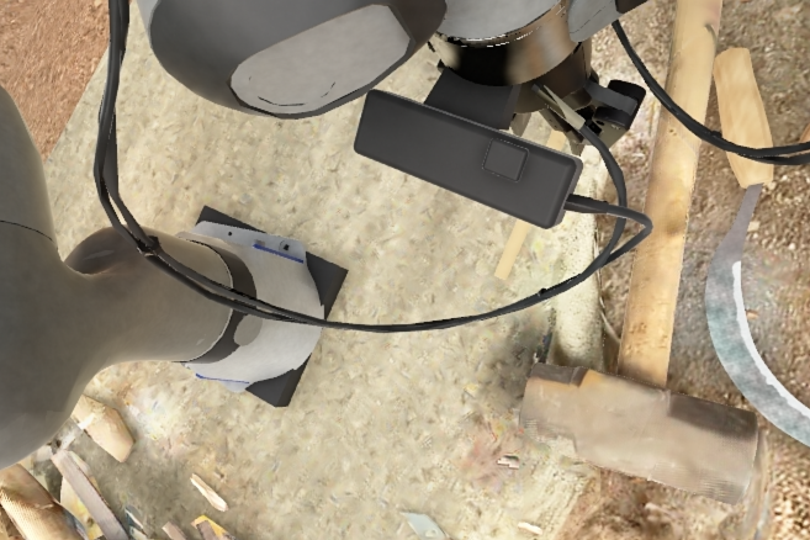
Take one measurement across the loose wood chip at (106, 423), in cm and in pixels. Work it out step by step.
Physical size: about 5.0 cm
Endpoints: (93, 440), (118, 409)
Size in pixels = sqrt((118 - 93)^2 + (440 - 409)^2) = 40 px
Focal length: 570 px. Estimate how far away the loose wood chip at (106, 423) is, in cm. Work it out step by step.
Distance = focal length * physical size / size in pixels = 570 * 5.0 / 40 = 71.2 cm
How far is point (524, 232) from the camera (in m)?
0.579
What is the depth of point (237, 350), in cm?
54.2
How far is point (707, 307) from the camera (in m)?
0.510
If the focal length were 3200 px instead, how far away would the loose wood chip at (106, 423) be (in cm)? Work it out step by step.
Distance = focal length * physical size / size in pixels = 3200 * 5.0 / 40 = 400.0 cm
